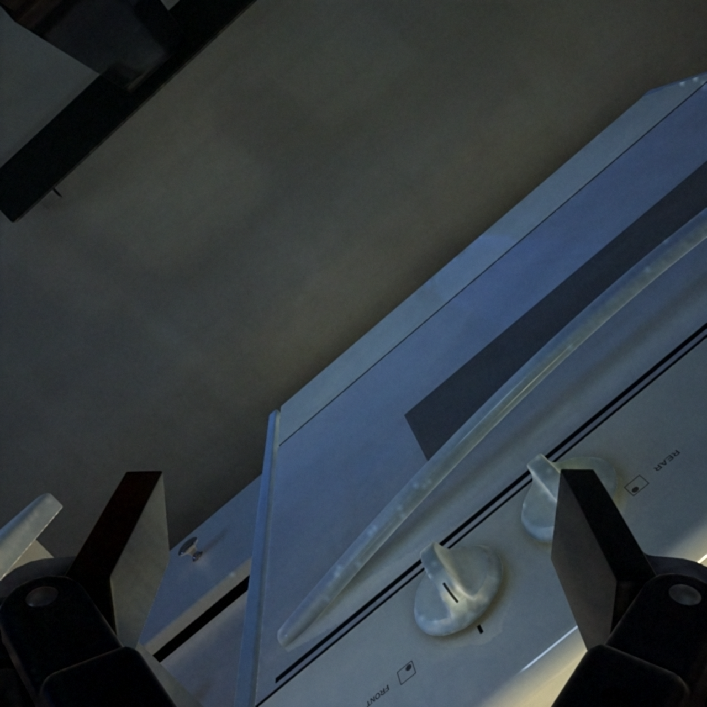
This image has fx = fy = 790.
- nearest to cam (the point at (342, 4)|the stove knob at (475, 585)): The stove knob at (475, 585).
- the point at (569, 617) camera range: 35.6 centimeters.
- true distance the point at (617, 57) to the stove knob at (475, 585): 106.5 centimeters.
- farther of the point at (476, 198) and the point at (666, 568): The point at (476, 198).
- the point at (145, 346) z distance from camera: 125.6 centimeters.
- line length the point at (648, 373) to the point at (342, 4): 91.3 centimeters.
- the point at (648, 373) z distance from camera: 47.3 centimeters.
